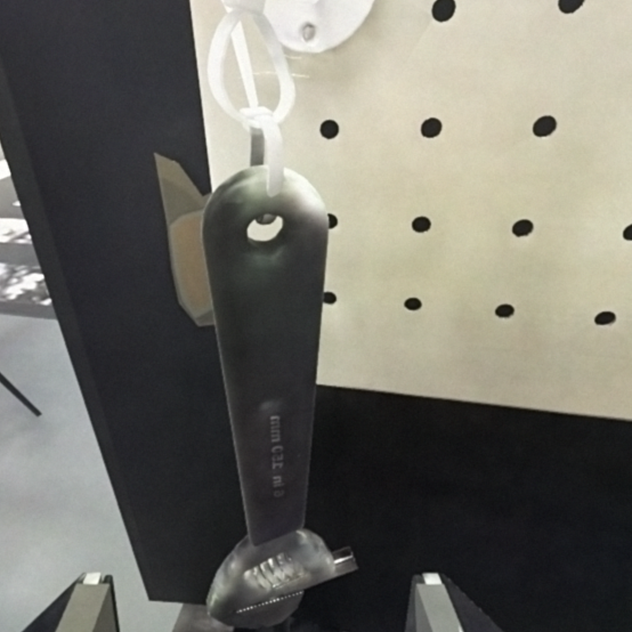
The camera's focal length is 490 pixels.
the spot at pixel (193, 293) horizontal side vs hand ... left
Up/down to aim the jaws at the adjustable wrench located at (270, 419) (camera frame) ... up
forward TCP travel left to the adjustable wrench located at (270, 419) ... 1.9cm
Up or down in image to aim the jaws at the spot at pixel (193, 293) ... up
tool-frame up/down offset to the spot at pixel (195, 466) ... 10.0cm down
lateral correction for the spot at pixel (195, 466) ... left
